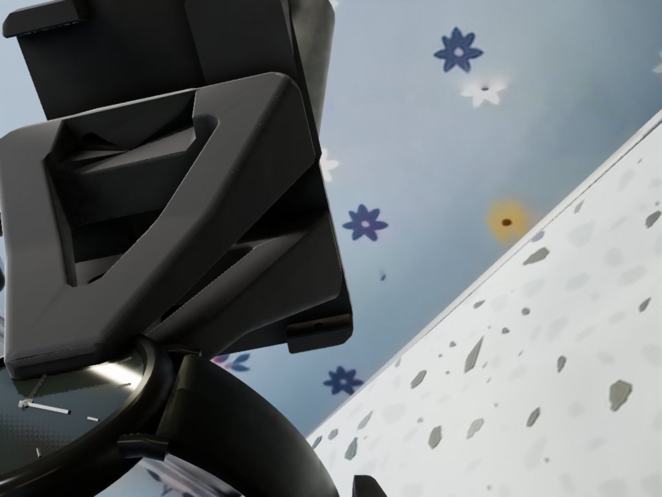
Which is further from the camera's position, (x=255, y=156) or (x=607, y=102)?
(x=607, y=102)

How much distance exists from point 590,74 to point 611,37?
1.29 inches

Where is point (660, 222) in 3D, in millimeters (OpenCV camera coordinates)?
(204, -16, 422)

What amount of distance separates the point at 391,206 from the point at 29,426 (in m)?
0.561

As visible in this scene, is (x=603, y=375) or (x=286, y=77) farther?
(x=603, y=375)

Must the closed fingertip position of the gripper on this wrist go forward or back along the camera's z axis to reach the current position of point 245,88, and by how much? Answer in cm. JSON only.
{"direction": "forward", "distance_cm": 3.2}

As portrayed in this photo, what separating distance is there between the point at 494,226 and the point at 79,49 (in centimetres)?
51.7

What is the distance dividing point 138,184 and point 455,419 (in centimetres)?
36.8

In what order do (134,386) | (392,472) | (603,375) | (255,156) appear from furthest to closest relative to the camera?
1. (392,472)
2. (603,375)
3. (255,156)
4. (134,386)

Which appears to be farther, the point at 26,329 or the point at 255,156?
the point at 255,156

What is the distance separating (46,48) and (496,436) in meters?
0.344

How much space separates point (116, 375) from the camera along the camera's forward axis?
0.086 m

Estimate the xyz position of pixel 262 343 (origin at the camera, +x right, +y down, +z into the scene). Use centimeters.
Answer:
(-2.0, 2.8, 19.8)

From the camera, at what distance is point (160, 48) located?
0.547ft

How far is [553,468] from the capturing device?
0.362m

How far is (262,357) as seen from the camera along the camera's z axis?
2.306 ft

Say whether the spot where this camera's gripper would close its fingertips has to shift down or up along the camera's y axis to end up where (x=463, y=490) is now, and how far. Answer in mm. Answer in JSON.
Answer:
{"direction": "down", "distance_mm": 104}

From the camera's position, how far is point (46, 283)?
0.104 metres

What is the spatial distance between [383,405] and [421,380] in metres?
0.045

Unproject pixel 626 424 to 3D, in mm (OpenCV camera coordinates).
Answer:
(148, 88, 341)

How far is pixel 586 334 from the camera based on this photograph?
411 mm

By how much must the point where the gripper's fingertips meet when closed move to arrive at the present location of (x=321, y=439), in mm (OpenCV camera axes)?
(-7, 130, 502)

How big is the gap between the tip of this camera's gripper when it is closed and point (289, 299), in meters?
0.041

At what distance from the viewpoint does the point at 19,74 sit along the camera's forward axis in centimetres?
58.9

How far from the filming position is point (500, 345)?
1.564 ft

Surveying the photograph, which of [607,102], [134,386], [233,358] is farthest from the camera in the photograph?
[233,358]

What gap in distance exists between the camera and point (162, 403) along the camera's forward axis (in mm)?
81
